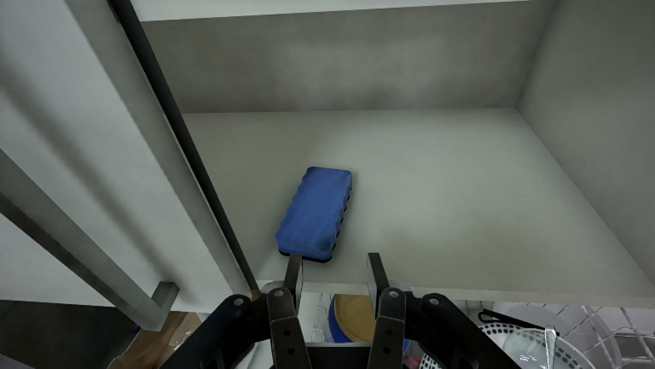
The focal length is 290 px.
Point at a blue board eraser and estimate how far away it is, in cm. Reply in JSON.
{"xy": [333, 187], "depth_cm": 30.6}
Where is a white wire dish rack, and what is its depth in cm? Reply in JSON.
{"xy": [582, 307], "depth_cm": 61.4}
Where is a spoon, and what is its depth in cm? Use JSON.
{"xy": [552, 343], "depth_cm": 50.8}
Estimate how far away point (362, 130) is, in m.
0.423
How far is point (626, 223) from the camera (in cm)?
25.5
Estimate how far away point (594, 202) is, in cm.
29.0
